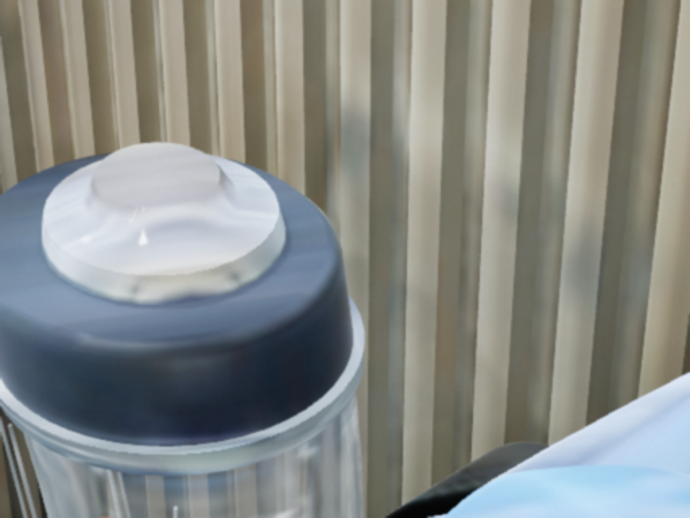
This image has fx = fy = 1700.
Question: What is the distance between the surface at column 159, row 348 and the surface at column 634, row 476, measured point to point? A rough figure will do. Reply in plain English.
Answer: The distance is about 28 cm.

Question: Taking depth into account, what's the distance between the surface at column 224, row 355 and the surface at column 150, row 306? A rough figure will do. Reply in plain English.
Answer: About 3 cm, straight-line.

Question: Work out how far the surface at column 496, row 453 is from the surface at column 285, row 356. A rough figure will do. Reply in plain English.
Answer: About 10 cm.

Question: Let me know the depth of the surface at column 159, row 348. A rough figure will do. Reply in plain English.
Answer: That's 53 cm.

Question: From where this photo was taken, how far away is the surface at column 496, row 453? A rough figure will do. Reply in plain English.
Answer: 61 cm or so.

Question: Which is at less depth: the surface at column 634, row 476 or the surface at column 433, row 488? Reply in plain English.
Answer: That's the surface at column 634, row 476.

Question: Tell me the distance between the camera and the surface at column 150, row 306. A rough figure will do. Reply in plain English.
Answer: It's 55 cm away.

Question: 100 cm — is the surface at column 224, row 355 closer than that to the camera? (Y/N)
Answer: Y.

